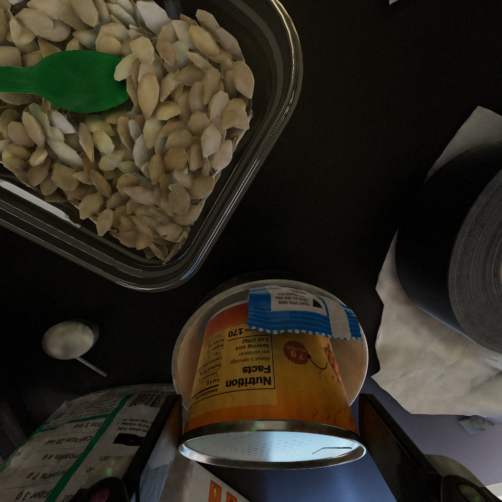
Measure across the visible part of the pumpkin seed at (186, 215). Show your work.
Real size ≈ 1.7 cm
Edge pixels: (176, 222), (202, 207)
Apparent size = sqrt((202 - 176)^2 + (222 - 207)^2) = 30 px
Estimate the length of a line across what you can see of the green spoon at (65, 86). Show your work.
Real size ≈ 2.9 cm
Edge pixels: (65, 50), (65, 109)
Apparent size = 109 - 50 = 59 px
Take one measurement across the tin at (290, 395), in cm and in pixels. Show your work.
Real size ≈ 7.3 cm
Edge pixels: (196, 374), (351, 410)
Apparent size = sqrt((351 - 196)^2 + (410 - 374)^2) = 159 px
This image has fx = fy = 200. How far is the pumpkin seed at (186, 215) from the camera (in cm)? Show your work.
Distance = focal length * real size / apparent size = 200 * 1.7 / 30 = 11.3 cm
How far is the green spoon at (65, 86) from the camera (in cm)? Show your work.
Distance = focal length * real size / apparent size = 200 * 2.9 / 59 = 9.8 cm
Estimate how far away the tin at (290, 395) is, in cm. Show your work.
Distance = focal length * real size / apparent size = 200 * 7.3 / 159 = 9.2 cm
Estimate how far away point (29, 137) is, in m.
0.107
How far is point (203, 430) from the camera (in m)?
0.078
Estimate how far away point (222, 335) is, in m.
0.109
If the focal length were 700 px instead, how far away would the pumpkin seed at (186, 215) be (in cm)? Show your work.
Distance = focal length * real size / apparent size = 700 * 1.7 / 30 = 39.7 cm
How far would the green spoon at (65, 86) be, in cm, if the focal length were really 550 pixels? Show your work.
Distance = focal length * real size / apparent size = 550 * 2.9 / 59 = 27.0 cm
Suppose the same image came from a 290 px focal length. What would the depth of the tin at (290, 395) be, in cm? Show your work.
Distance = focal length * real size / apparent size = 290 * 7.3 / 159 = 13.3 cm
